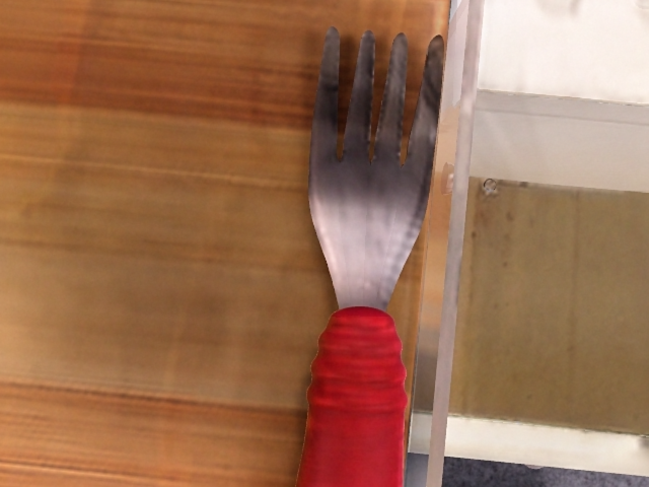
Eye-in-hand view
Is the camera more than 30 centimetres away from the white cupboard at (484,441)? no
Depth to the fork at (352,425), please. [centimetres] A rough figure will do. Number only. 9
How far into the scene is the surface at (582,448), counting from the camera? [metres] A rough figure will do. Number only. 0.18
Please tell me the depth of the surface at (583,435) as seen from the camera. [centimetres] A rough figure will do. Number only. 18
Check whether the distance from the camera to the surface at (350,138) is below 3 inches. no
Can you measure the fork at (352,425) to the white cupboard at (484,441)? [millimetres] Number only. 111
